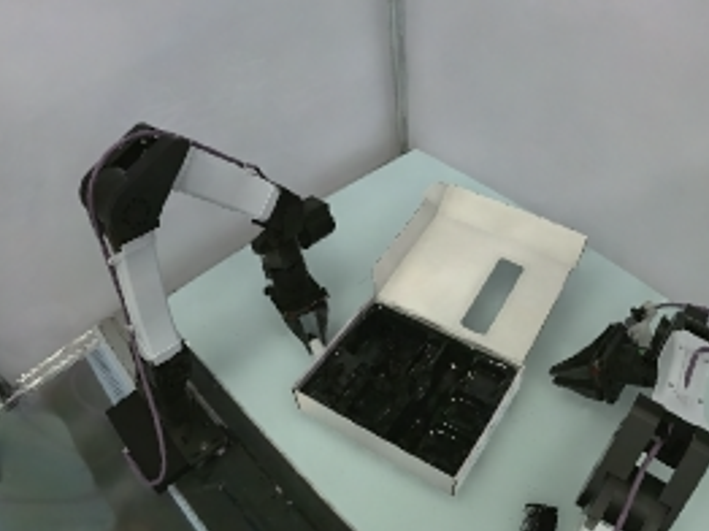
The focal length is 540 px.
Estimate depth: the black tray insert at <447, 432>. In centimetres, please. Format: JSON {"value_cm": 71.0}
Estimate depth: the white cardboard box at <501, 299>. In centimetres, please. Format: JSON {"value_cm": 83.2}
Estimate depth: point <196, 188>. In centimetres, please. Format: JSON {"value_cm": 62.3}
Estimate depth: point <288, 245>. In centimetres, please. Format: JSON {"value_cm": 79.8}
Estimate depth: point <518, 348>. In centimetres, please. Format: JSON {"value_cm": 77.4}
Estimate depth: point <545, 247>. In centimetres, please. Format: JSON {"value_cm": 87.2}
